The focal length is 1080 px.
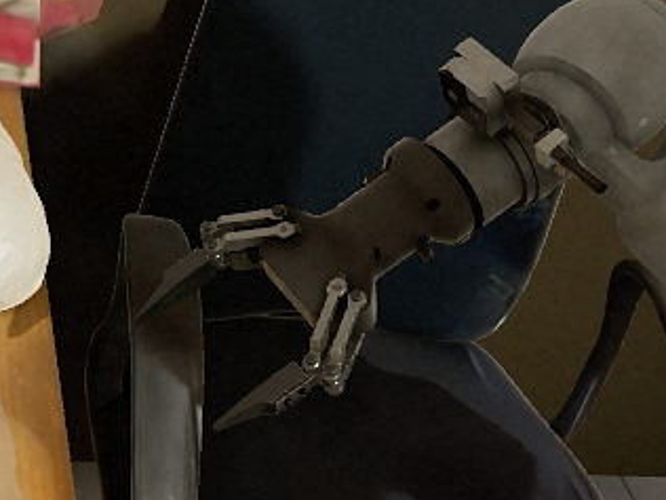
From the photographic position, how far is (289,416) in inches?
48.96

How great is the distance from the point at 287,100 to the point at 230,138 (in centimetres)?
6.9

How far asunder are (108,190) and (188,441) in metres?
0.508

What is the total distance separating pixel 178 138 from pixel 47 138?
0.212 meters

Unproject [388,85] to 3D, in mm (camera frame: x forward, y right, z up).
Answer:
(1212, 51, 171)

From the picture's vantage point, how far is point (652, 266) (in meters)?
0.716

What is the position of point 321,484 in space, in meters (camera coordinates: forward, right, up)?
(1.189, -0.015, -0.257)

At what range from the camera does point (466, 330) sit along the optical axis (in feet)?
4.624

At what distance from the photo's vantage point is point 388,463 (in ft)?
4.116

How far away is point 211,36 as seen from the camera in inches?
43.41

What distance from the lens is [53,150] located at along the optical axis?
4.206ft

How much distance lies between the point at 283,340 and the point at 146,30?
15.65 inches

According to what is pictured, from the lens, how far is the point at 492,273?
52.61 inches

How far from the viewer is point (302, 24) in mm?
1109

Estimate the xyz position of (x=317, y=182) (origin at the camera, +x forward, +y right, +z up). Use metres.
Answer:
(1.234, -0.023, 0.073)

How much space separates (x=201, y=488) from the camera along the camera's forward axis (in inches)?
43.58
